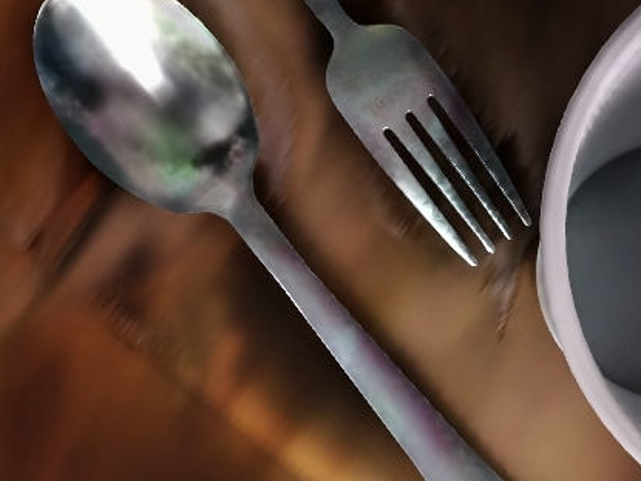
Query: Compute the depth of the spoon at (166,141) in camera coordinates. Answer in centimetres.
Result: 44.8cm
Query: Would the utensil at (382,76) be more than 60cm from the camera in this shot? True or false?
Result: false
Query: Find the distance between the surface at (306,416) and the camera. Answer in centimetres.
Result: 44.7cm
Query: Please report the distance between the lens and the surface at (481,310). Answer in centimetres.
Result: 44.5cm
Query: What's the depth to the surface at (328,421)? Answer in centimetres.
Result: 44.6cm
